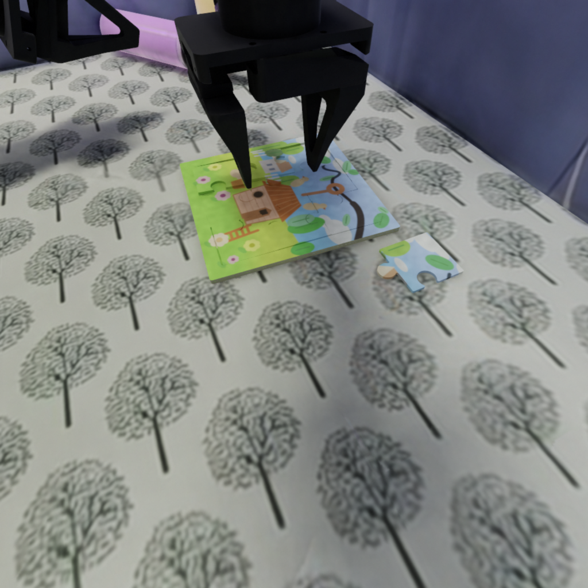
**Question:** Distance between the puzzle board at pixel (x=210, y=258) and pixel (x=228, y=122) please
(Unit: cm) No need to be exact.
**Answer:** 9 centimetres

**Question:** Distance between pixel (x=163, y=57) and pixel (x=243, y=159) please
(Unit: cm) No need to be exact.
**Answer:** 32 centimetres

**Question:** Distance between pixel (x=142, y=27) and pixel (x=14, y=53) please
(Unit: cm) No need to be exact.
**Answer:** 25 centimetres

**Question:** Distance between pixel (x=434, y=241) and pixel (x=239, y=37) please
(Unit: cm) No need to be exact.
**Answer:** 18 centimetres

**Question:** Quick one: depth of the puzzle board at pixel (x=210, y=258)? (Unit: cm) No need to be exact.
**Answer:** 24 centimetres

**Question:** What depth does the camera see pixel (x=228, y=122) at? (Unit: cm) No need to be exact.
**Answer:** 19 centimetres

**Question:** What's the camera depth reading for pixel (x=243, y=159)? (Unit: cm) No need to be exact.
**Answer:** 23 centimetres

